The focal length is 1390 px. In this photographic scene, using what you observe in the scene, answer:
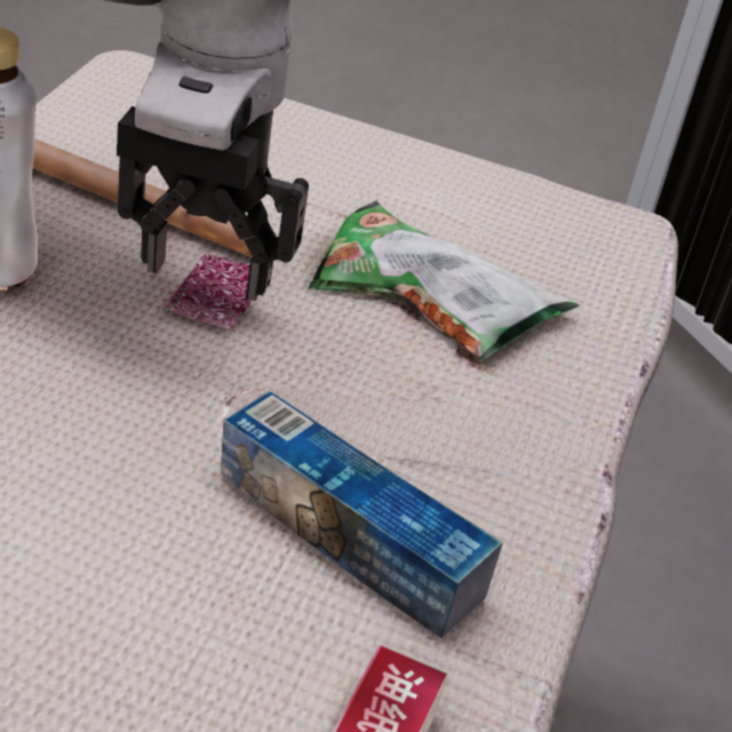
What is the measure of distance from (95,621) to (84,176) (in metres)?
0.461

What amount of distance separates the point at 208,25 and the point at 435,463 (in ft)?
1.099

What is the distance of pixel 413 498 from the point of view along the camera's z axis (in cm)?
87.0

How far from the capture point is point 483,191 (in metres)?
1.270

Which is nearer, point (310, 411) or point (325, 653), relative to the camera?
point (325, 653)

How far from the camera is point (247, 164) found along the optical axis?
905 mm

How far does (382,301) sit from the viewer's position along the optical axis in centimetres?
111.6

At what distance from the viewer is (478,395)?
3.419 feet

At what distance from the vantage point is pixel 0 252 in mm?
1024

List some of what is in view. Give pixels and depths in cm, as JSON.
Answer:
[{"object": "blue box", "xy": [360, 525], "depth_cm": 85.6}]

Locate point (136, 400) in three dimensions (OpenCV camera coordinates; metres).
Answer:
(-0.162, 0.025, 0.982)

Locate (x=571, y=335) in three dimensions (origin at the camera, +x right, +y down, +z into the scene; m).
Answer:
(0.165, -0.024, 1.117)

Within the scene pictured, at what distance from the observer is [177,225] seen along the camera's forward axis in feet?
3.750

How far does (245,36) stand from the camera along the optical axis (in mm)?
898

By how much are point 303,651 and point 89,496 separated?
18.1 cm

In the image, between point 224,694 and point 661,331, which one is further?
point 661,331

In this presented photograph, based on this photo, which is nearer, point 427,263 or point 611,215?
point 427,263

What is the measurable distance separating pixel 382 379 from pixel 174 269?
0.654 ft
